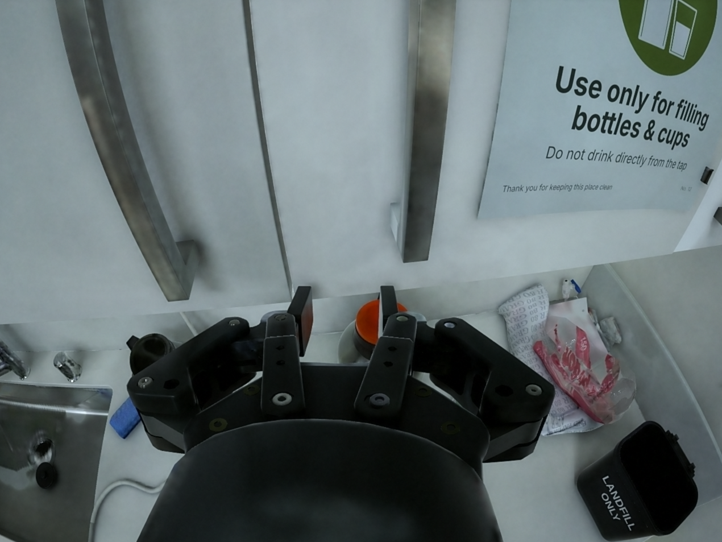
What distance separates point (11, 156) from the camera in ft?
0.361

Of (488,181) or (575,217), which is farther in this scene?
(575,217)

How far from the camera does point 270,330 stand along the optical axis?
0.132 metres

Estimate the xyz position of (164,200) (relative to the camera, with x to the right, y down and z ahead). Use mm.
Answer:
(-95, -34, 150)

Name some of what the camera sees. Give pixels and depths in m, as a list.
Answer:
- plastic bag [588, 381]: 0.539 m
- black landfill bin [663, 497]: 0.367 m
- white cord [107, 491]: 0.466 m
- black disc [47, 476]: 0.558 m

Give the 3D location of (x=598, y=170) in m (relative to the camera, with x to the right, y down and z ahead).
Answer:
(0.141, -0.059, 0.170)

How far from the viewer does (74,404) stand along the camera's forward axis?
0.702 meters

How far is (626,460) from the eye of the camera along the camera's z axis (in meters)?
0.470

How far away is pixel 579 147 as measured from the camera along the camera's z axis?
15.8 cm

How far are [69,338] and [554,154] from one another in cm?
100.1

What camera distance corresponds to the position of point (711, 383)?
1.299ft

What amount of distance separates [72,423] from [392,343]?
1.078 m

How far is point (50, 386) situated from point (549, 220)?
1084mm

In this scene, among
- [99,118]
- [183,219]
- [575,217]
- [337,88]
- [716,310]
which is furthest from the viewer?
[716,310]

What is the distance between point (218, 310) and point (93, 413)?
550 millimetres

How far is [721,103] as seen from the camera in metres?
0.135

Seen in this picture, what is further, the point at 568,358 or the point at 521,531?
the point at 568,358

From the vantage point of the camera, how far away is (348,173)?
157mm
